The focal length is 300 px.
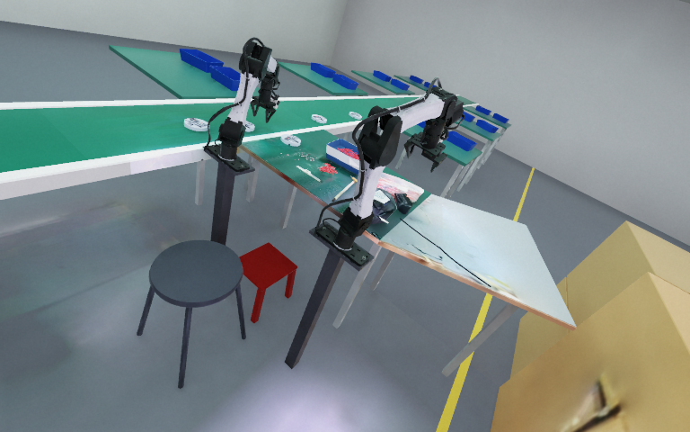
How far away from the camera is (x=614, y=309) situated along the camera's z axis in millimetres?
1235

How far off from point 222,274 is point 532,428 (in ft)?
4.611

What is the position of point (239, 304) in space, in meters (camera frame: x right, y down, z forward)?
(-0.464, 0.389, 1.303)

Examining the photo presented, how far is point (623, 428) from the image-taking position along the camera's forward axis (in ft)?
2.775

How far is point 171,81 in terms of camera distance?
5.570 ft

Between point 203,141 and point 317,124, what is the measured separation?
0.827 m

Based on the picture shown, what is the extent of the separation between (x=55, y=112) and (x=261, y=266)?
3.343 feet

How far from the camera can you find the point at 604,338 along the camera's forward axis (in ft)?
3.842

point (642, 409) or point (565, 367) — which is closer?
point (642, 409)

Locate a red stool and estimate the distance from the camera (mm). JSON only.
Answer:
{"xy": [257, 267], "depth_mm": 1532}

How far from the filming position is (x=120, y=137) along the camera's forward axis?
3.649 feet

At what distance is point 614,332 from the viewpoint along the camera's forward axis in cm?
114.3

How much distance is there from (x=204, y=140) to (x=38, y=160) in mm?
534

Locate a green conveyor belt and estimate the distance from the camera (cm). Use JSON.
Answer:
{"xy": [105, 134], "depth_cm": 109.5}

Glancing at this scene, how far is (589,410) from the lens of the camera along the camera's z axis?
1002 mm

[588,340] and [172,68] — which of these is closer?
[588,340]

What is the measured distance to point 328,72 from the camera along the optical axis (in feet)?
10.395

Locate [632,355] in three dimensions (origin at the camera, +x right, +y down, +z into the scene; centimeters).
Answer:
(96.0, 46.3, 98.8)

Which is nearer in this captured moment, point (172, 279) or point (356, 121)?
point (172, 279)
